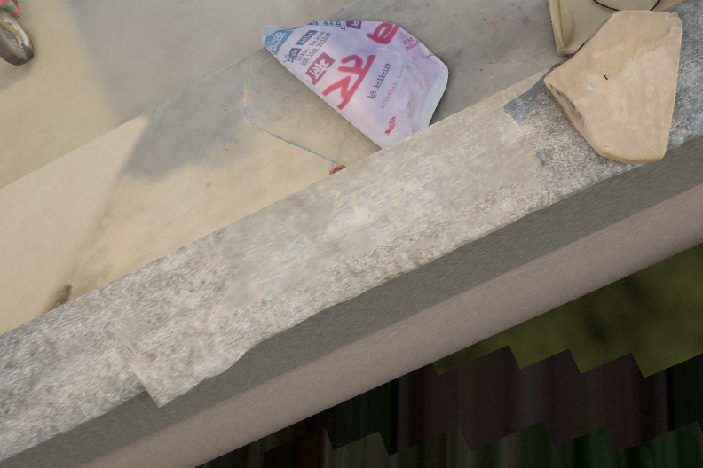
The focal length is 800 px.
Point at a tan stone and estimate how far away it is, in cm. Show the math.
Pixel: (629, 49)
Edges: (602, 156), (617, 11)
Size in the image = √((617 - 602)² + (156 - 11)²) = 146 px
Actual size ≈ 28.6 cm
Depth = focal length × actual size / size in the image = 800 × 28.6 / 146 = 156.7 cm
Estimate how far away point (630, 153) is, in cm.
150.3
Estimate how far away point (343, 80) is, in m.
2.03
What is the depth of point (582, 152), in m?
1.58
